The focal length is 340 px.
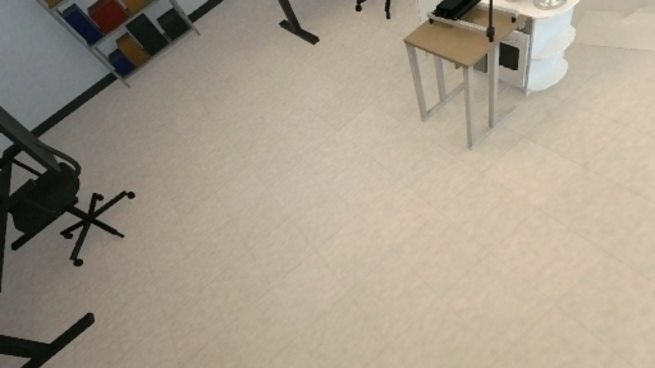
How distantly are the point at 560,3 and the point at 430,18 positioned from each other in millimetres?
572

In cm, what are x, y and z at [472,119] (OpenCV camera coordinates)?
(72.6, -32.3, 171.2)

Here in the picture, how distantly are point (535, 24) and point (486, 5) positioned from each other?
0.280 meters

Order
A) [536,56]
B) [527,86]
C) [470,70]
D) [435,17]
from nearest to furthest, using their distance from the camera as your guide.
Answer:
[470,70] → [435,17] → [536,56] → [527,86]

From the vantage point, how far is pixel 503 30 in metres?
1.478

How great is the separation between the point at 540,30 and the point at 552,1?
0.123 m

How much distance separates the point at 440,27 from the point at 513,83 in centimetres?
63.0

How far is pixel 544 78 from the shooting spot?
191.1 centimetres

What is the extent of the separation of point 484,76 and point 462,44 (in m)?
0.734

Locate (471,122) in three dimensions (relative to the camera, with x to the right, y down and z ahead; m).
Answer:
(0.723, -0.312, 1.718)

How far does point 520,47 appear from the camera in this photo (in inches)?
68.76

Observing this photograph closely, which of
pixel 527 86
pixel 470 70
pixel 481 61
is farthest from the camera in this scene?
pixel 481 61

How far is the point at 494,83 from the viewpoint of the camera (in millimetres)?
1638

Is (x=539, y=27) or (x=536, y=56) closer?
(x=539, y=27)

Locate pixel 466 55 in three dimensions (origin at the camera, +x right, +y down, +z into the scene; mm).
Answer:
(598, -554, 1474)

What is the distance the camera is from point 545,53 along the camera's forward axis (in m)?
1.738

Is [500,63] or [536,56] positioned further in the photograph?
[500,63]

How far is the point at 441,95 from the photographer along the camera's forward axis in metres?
2.067

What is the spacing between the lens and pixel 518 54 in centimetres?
178.8

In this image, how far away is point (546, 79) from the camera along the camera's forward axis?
6.234 ft

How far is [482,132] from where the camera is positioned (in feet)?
6.217

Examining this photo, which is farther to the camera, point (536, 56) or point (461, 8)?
point (536, 56)

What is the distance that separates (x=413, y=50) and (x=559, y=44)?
74.3cm
